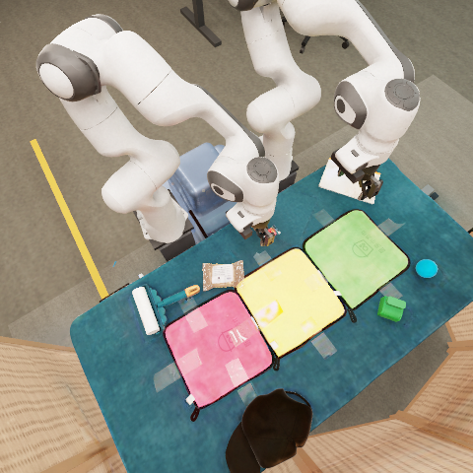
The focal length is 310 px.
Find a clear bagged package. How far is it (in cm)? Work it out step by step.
Pixel: (214, 280)
Edges: (203, 276), (244, 274)
Apparent size = √((244 − 203)² + (276 − 274)²) = 41 px
True size ≈ 14.6 cm
Distance = focal length × true size ÷ apparent size = 310 × 14.6 ÷ 41 = 110.4 cm
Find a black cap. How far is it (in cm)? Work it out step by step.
Pixel: (270, 432)
Edges: (241, 420), (296, 450)
Apparent size = √((296 − 241)² + (450 − 420)²) = 63 px
True size ≈ 17.3 cm
Distance = focal length × true size ÷ apparent size = 310 × 17.3 ÷ 63 = 85.1 cm
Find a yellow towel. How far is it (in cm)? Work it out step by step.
Pixel: (292, 306)
Edges: (256, 268), (312, 337)
Apparent size = √((312 − 256)² + (337 − 268)²) = 89 px
True size ≈ 29.6 cm
Distance = focal length × true size ÷ apparent size = 310 × 29.6 ÷ 89 = 103.1 cm
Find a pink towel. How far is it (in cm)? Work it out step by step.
Pixel: (231, 343)
Edges: (154, 383), (252, 315)
Apparent size = √((252 − 154)² + (383 − 315)²) = 119 px
True size ≈ 38.1 cm
Distance = focal length × true size ÷ apparent size = 310 × 38.1 ÷ 119 = 99.3 cm
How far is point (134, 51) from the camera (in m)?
0.585
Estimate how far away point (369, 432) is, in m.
1.367
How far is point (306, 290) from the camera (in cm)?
109.7
